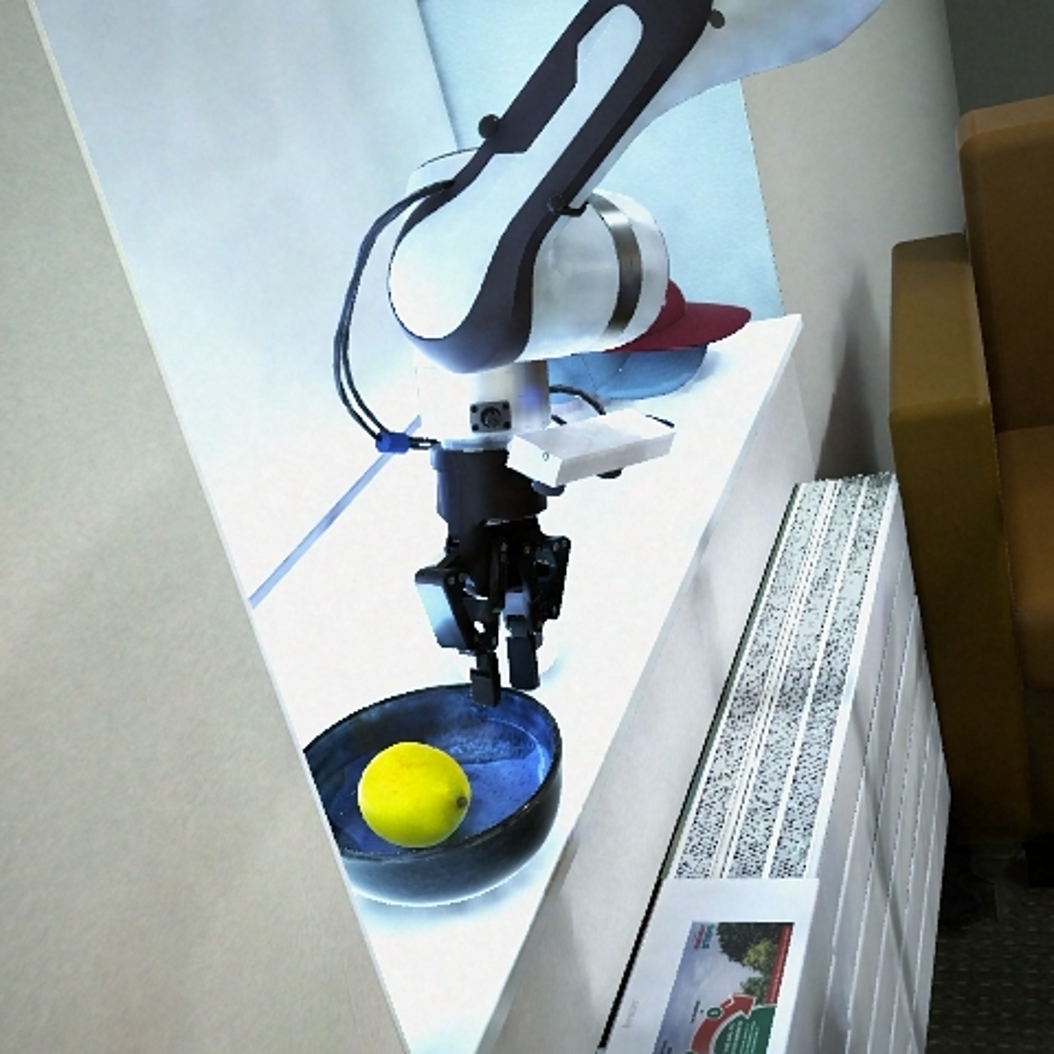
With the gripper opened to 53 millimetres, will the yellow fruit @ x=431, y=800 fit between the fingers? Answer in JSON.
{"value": false}
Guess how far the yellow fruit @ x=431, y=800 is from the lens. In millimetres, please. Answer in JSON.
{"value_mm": 918}
